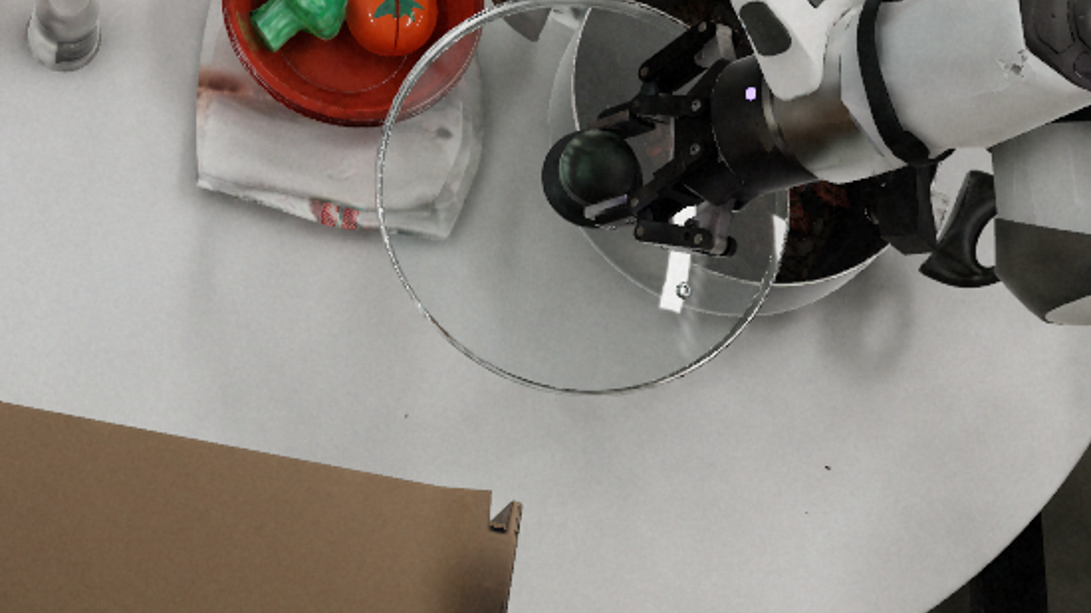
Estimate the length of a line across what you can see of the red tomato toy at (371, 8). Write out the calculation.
True size ≈ 3.3 cm
Edges: (345, 8), (396, 8)
Size in pixels = 396 − 345 = 51 px
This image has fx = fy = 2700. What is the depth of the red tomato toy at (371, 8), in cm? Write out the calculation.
Distance from the camera = focal length × true size ÷ size in pixels = 2700 × 3.3 ÷ 51 = 174.7 cm
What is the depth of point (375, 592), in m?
0.927
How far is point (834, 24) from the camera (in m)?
1.441
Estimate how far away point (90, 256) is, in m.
1.655
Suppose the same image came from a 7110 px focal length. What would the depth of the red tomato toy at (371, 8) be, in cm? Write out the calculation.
Distance from the camera = focal length × true size ÷ size in pixels = 7110 × 3.3 ÷ 51 = 460.1 cm
